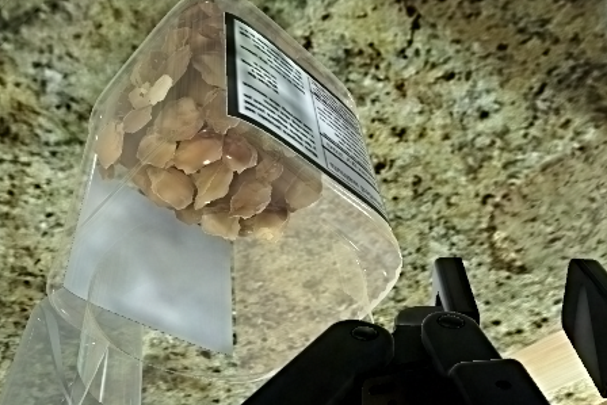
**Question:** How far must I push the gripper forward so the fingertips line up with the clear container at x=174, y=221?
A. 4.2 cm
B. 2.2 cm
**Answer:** B

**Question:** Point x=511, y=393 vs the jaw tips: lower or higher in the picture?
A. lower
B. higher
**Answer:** A

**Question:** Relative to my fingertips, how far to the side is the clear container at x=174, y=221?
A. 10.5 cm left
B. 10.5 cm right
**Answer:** A

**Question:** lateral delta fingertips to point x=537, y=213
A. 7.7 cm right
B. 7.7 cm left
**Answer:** A

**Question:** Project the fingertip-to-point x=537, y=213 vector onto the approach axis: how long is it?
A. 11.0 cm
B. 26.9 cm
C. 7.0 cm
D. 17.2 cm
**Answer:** B

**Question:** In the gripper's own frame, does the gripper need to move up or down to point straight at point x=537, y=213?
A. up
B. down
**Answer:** B

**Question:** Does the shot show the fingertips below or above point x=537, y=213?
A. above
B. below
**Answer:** B

